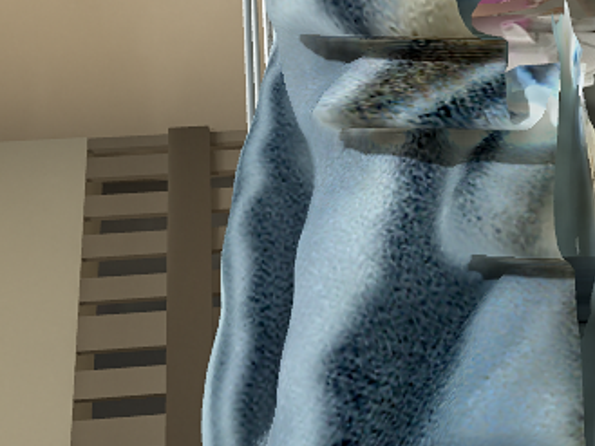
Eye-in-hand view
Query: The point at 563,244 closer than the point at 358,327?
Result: nope
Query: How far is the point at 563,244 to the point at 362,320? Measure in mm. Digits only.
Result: 52
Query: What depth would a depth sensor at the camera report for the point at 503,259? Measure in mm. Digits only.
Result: 113
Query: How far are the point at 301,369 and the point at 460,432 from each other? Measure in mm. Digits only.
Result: 16
